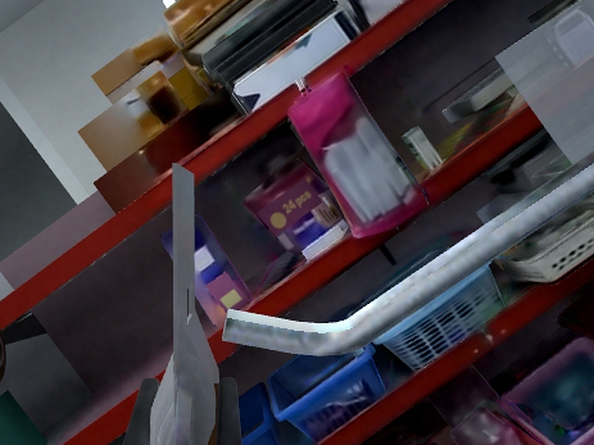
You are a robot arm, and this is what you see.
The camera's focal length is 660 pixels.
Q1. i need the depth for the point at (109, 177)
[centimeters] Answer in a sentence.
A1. The camera is 145 centimeters from the point at (109, 177).

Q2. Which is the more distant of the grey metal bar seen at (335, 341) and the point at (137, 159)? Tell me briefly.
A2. Looks like the point at (137, 159).

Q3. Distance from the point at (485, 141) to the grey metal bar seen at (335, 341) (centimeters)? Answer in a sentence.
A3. It's about 127 centimeters.

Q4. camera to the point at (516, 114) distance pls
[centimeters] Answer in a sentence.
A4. That's 136 centimeters.

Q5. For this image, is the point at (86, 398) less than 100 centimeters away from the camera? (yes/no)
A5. No

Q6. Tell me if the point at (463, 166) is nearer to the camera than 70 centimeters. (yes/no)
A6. No

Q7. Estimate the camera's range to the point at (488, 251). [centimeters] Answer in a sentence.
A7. The point at (488, 251) sits about 15 centimeters away.

